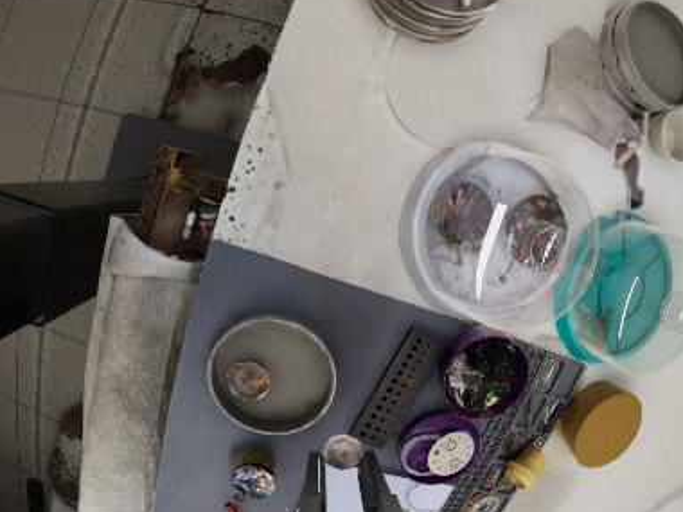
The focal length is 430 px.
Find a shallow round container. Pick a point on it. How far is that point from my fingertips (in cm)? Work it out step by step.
Where the fingertips would meet: at (341, 466), depth ≈ 18.5 cm
Shallow round container: at (284, 358), depth ≈ 22.9 cm
Ahead = object depth - fingertip depth = 22.9 - 18.5 = 4.4 cm
Right of the fingertips ≈ -2.9 cm
Down from the fingertips ≈ -4.4 cm
Distance = √(ahead² + right² + down²) = √(4.4² + (-2.9)² + (-4.4)²) = 6.9 cm
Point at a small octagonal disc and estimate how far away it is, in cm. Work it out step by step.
Location: (351, 450)
Edge pixels: (323, 452), (363, 452)
Apparent size = 363 - 323 = 40 px
True size ≈ 1.7 cm
Distance from the camera = focal length · true size / apparent size = 430 · 1.7 / 40 = 18.3 cm
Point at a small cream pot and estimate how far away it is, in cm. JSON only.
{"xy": [678, 142], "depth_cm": 19.1}
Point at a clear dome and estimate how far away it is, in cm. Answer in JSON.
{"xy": [482, 245], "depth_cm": 16.6}
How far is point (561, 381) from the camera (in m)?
0.24
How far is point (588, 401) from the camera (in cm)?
22.4
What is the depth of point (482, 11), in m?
0.15
